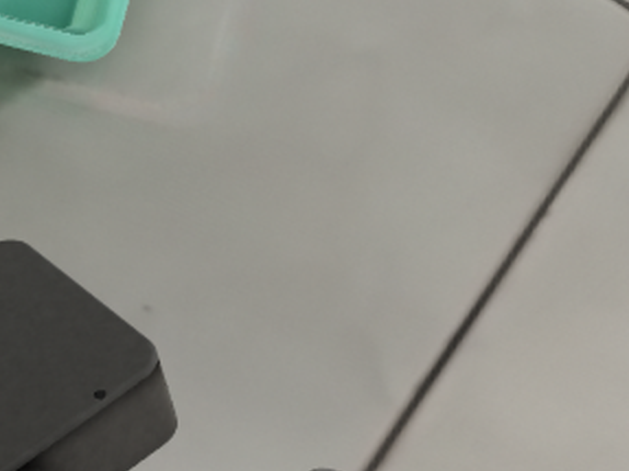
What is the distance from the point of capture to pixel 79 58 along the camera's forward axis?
5.272ft

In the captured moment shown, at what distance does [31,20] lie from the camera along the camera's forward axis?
64.74 inches

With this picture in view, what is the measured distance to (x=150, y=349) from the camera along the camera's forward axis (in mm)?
1374

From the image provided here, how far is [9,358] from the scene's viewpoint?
138.5 cm

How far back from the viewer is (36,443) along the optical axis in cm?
134.7

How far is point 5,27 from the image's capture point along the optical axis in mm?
1601

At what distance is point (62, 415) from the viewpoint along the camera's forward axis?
135.6cm
